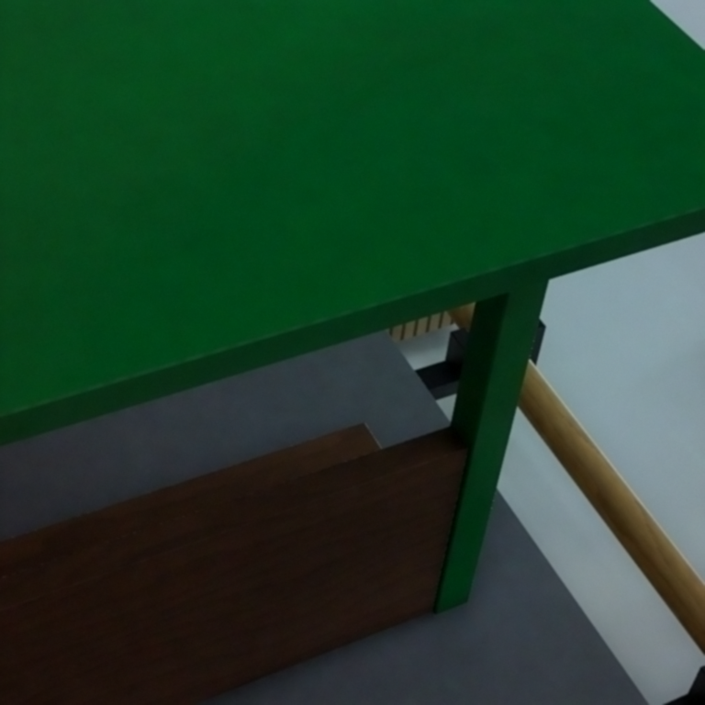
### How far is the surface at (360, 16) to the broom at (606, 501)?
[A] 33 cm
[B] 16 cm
B

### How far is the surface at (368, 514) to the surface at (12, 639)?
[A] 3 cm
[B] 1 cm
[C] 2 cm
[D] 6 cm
D

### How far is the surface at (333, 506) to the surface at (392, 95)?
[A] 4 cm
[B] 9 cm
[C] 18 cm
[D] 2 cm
B

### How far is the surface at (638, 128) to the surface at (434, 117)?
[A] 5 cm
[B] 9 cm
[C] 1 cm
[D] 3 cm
D

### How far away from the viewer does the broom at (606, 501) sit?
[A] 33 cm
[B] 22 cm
A

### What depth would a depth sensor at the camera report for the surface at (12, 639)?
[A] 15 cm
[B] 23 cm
B

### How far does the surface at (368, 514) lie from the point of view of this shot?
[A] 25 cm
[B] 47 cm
A

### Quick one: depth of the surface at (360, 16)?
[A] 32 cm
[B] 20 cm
B

